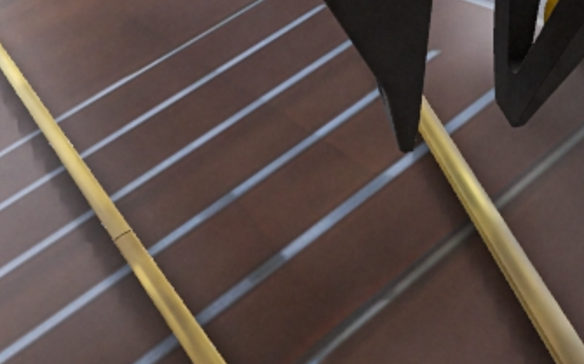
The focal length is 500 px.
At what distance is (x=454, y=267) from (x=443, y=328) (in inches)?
0.77

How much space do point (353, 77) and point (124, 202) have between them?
0.103m

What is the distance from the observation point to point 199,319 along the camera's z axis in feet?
0.473

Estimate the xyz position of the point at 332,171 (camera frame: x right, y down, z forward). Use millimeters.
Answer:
(13, -2, 176)

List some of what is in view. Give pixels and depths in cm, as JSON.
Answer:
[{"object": "long yellow strip", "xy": [75, 164], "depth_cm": 19.8}]

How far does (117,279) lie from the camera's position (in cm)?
16.0

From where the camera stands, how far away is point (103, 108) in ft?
0.759

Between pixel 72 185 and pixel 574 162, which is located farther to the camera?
pixel 72 185

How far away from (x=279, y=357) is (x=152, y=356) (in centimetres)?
3.7

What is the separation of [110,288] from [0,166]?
0.320 feet

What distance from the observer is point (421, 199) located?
16.0 centimetres

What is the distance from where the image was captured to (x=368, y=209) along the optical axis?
16.1 cm

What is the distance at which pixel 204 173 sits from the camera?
188mm

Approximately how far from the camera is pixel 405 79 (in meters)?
0.110

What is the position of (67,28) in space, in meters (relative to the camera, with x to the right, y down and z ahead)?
(-0.129, -0.085, 0.295)

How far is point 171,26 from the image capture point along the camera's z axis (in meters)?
0.272
